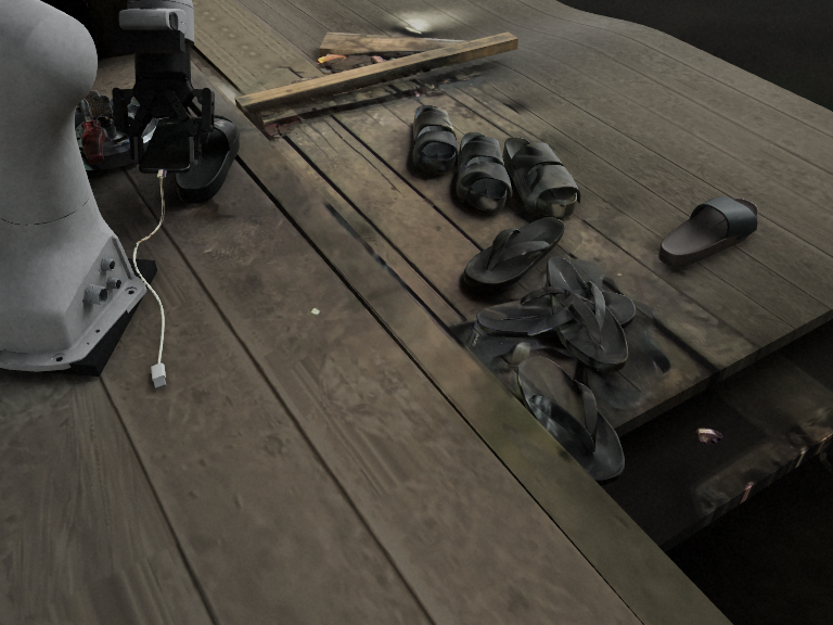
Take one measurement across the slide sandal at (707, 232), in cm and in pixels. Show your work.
Actual size ≈ 9.3 cm
Edges: (696, 207), (717, 252)
Apparent size = √((717 − 696)² + (252 − 207)²) = 50 px
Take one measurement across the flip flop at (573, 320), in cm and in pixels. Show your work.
Actual size ≈ 9.1 cm
Edges: (556, 330), (605, 302)
Apparent size = √((605 − 556)² + (330 − 302)²) = 56 px
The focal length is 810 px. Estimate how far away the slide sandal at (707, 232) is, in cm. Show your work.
Distance = focal length × actual size / apparent size = 810 × 9.3 / 50 = 150.7 cm
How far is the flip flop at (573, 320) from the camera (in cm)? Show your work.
Distance = focal length × actual size / apparent size = 810 × 9.1 / 56 = 131.6 cm
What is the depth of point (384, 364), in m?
0.982
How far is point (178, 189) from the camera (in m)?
1.232
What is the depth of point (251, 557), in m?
0.786
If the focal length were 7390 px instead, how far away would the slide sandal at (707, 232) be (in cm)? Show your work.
Distance = focal length × actual size / apparent size = 7390 × 9.3 / 50 = 1374.5 cm
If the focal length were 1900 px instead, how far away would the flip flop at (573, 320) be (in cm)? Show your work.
Distance = focal length × actual size / apparent size = 1900 × 9.1 / 56 = 308.8 cm
